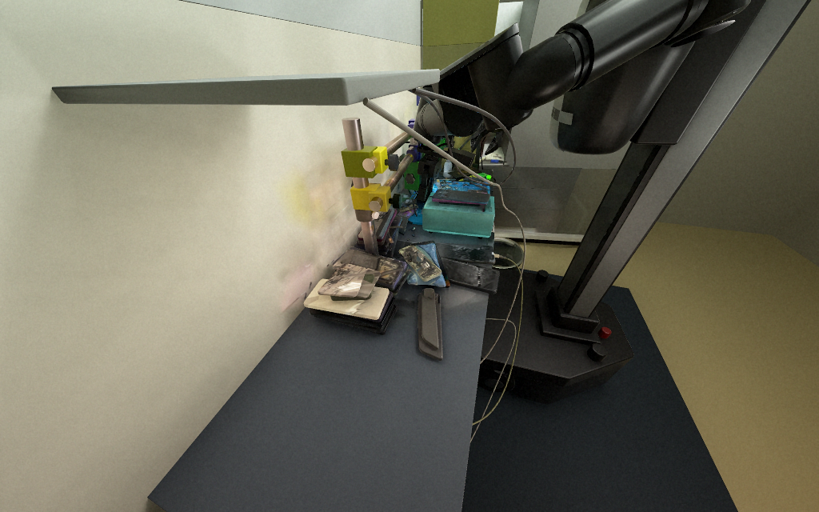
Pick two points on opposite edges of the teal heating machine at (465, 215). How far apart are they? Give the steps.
True size ≈ 20.9 cm
Edge pixels: (422, 213), (494, 218)
Apparent size = √((494 − 422)² + (218 − 213)²) = 72 px
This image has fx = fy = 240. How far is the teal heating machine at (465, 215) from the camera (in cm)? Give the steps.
Depth = focal length × true size ÷ apparent size = 240 × 20.9 ÷ 72 = 69.7 cm
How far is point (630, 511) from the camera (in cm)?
80.5
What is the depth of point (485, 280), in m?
0.58
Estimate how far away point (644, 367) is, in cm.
117.6
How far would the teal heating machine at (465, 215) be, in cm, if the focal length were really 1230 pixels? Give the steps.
Depth = focal length × true size ÷ apparent size = 1230 × 20.9 ÷ 72 = 357.0 cm
